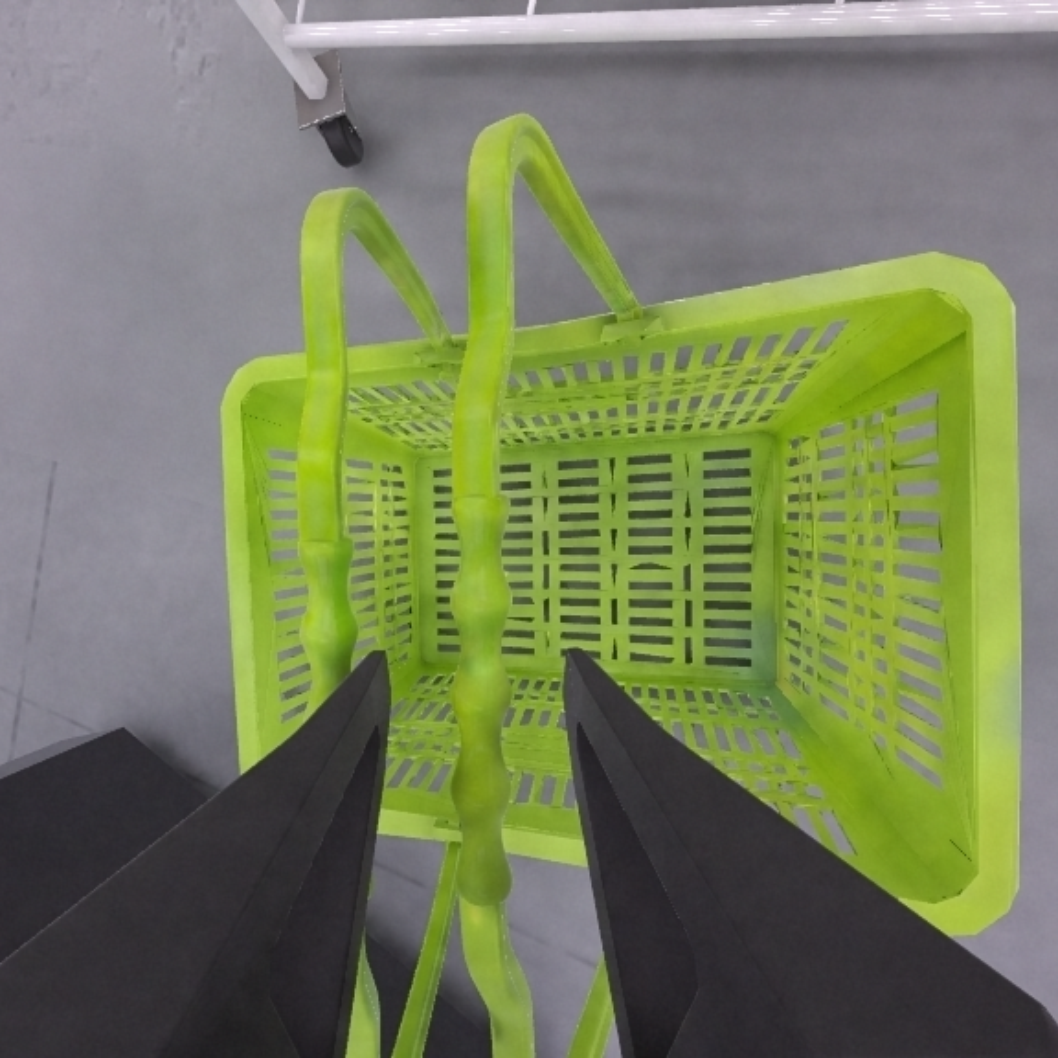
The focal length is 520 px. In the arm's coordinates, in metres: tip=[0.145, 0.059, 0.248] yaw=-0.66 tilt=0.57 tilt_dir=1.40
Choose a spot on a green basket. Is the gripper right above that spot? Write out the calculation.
Green basket: at (941, 309)
Spot straight below the gripper: (584, 556)
Offset right in the picture ~ 0.147 m
Offset up in the picture ~ 0.109 m
Picture right, in the arm's axes = (cos(yaw), sin(yaw)) = (cos(-0.66), sin(-0.66)) = (0.790, -0.613)
Picture up, in the arm's axes = (-sin(yaw), cos(yaw)) = (0.613, 0.790)
Move = offset right * picture right + offset up * picture up = 0.147 * (0.790, -0.613) + 0.109 * (0.613, 0.790) = (0.183, -0.004) m
New position = tip + move = (0.145, 0.059) + (0.183, -0.004) = (0.328, 0.055) m
Length of the move = sqrt(0.183**2 + (-0.004)**2) = 0.183 m
Lined up (within 0.02 m)? 0.183 >= 0.02, so no
